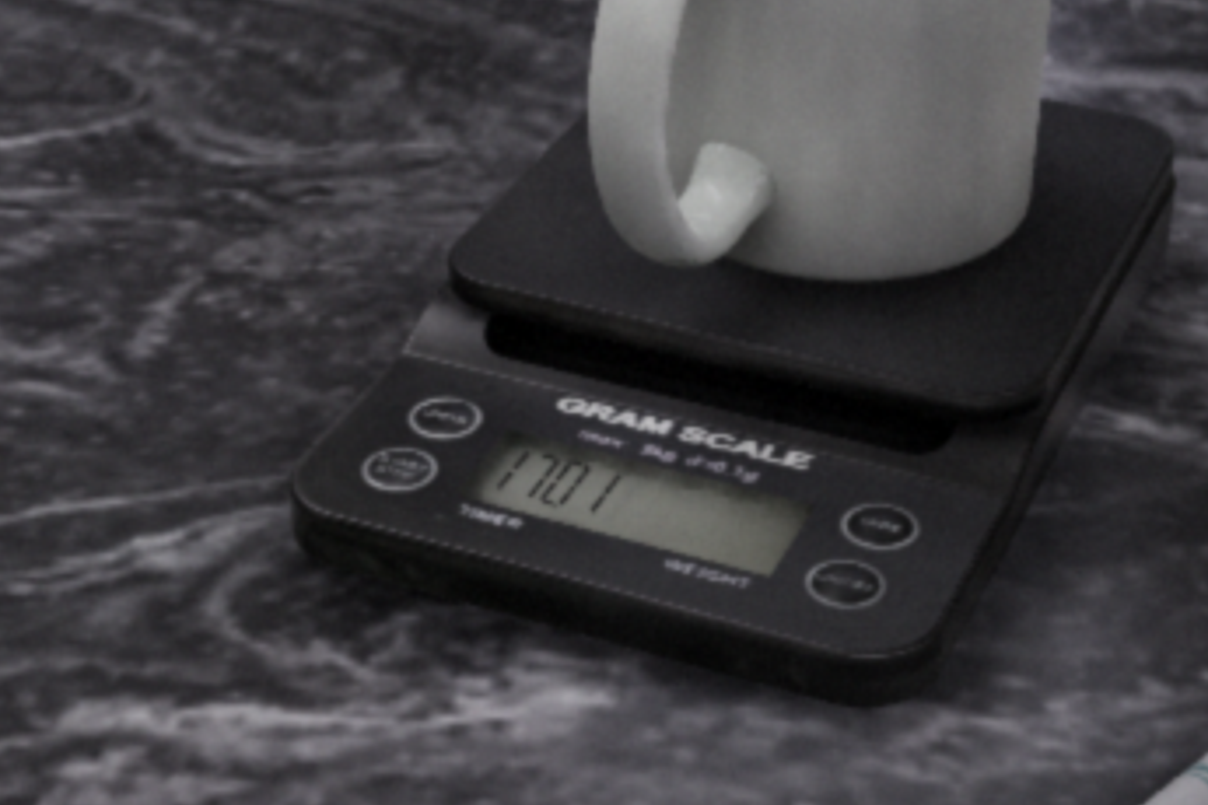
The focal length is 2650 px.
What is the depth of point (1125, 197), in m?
0.566
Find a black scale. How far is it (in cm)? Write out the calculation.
Location: (632, 519)
Opposite edges: (448, 263), (1068, 433)
Size in the image = √((1068 - 448)² + (433 - 263)²) = 643 px
Physical size ≈ 13.0 cm
Distance from the camera = focal length × physical size / size in the image = 2650 × 13.0 / 643 = 53.6 cm
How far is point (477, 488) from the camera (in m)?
0.505
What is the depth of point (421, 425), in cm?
51.7
